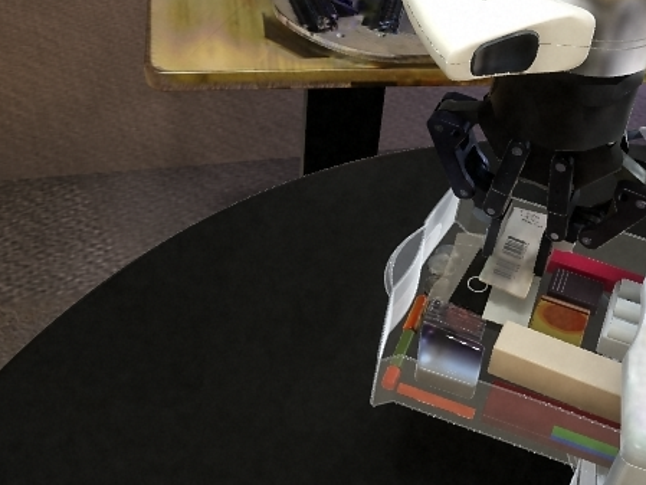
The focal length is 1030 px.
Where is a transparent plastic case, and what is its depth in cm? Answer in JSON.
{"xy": [474, 324], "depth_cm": 62.4}
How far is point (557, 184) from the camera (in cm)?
55.9
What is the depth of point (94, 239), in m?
1.751
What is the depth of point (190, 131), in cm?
197.0
